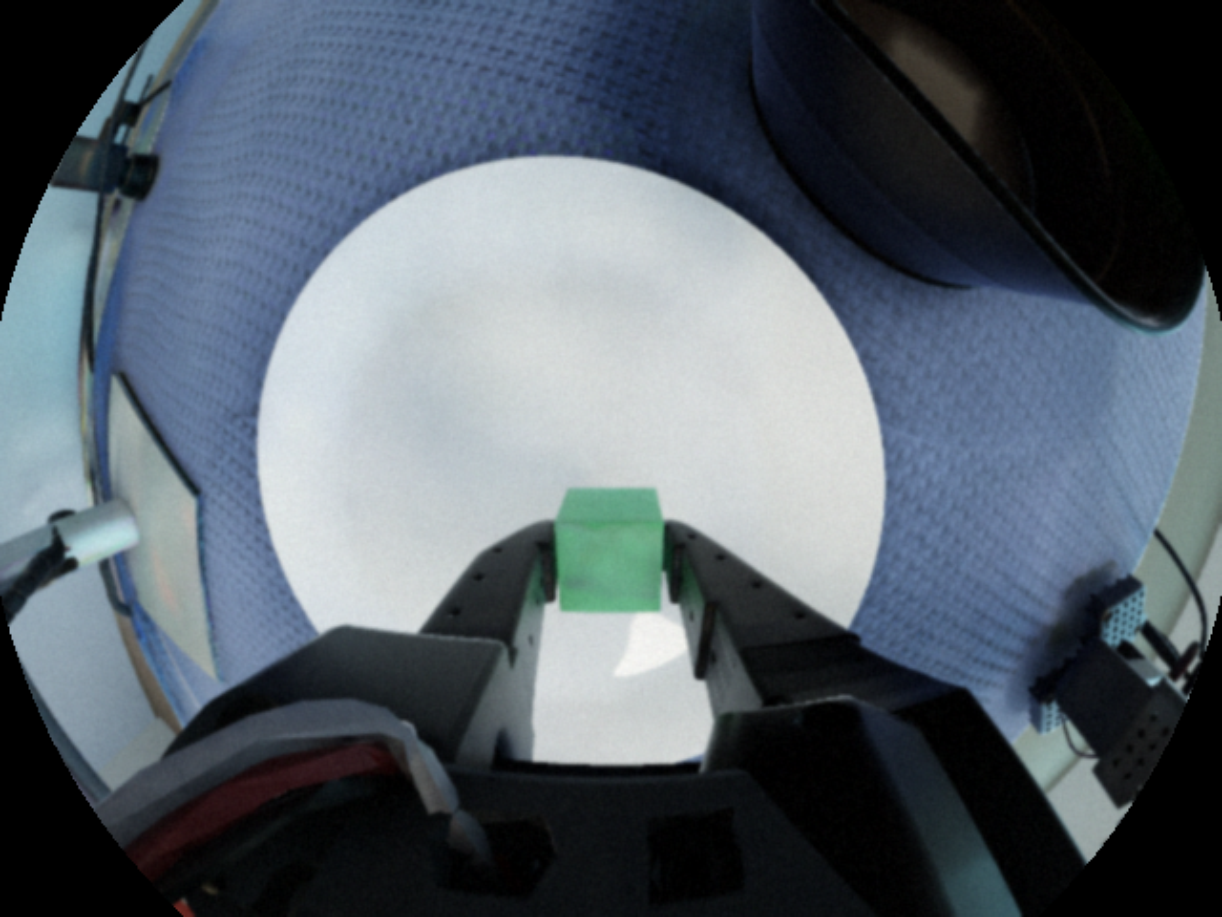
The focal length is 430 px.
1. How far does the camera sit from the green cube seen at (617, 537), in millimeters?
The camera is 77 millimeters from the green cube seen at (617, 537).
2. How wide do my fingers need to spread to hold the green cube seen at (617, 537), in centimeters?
I'd say 2.0 centimeters.
